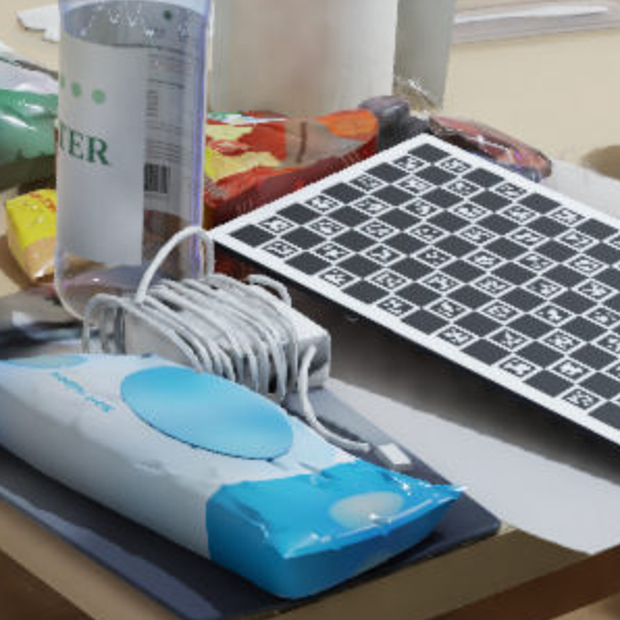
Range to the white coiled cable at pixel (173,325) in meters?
~1.40 m.
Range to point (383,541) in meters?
~1.26 m.
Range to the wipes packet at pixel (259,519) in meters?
~1.24 m.
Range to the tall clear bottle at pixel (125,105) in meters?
~1.43 m.
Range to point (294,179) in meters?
~1.57 m.
